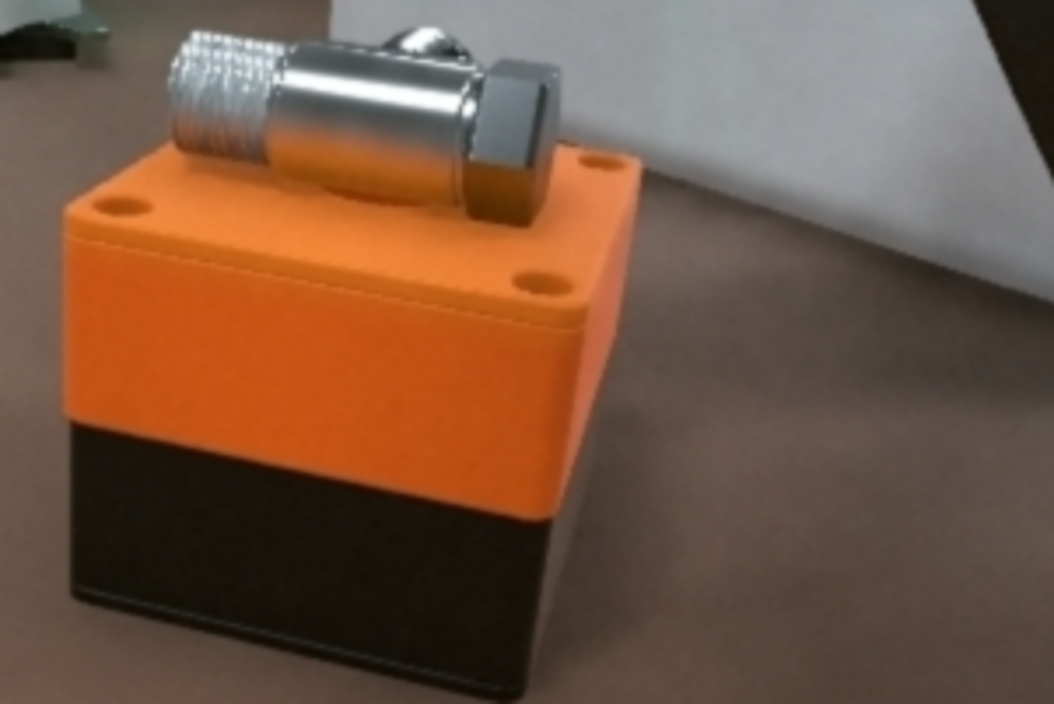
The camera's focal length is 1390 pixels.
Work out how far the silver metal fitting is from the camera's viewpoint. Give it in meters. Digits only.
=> 0.198
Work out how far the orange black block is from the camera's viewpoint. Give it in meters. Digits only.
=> 0.193
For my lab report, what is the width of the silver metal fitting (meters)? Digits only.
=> 0.022
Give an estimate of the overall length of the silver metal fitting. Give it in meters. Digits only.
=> 0.058
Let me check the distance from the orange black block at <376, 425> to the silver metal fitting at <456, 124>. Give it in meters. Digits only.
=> 0.044
